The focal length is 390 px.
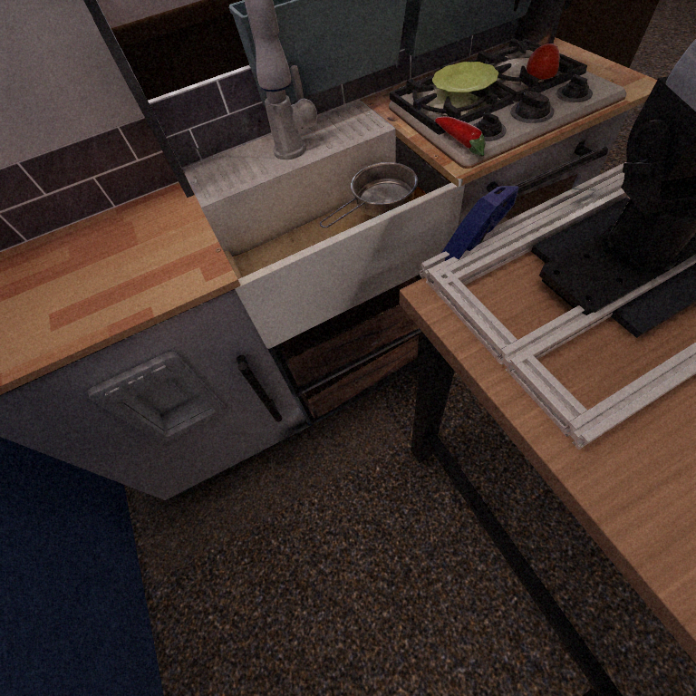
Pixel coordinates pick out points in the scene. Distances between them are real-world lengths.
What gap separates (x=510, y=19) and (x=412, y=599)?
1.04m

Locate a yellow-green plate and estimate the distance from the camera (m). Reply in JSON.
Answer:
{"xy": [461, 72], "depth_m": 0.601}

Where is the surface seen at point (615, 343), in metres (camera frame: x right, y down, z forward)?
(0.255, -0.004, 0.367)

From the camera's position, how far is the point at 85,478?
73.6 cm

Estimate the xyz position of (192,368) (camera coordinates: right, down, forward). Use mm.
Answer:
(-222, 29, 551)

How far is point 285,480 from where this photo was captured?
33.73 inches

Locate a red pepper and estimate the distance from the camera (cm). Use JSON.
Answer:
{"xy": [467, 131], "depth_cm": 51.6}

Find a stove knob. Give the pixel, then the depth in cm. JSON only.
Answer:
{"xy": [526, 108], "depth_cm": 54.9}

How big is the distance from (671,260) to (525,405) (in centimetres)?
20.7

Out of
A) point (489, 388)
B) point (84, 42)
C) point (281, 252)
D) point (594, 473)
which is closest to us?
point (594, 473)

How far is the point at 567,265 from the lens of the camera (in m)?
0.39

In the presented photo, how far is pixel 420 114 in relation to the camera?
0.58m

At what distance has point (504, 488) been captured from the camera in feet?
2.63

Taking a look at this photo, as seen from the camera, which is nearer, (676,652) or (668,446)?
(668,446)

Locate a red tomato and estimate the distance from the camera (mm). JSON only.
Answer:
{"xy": [549, 57], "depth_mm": 565}

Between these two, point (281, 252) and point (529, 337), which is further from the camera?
point (281, 252)

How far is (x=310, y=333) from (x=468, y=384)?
19.54 inches

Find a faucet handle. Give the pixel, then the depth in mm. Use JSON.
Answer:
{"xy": [308, 120], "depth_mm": 563}

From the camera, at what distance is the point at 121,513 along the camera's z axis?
31.24 inches

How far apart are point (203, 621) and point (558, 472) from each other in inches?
29.23

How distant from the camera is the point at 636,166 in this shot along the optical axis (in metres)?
0.33

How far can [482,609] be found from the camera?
697 millimetres
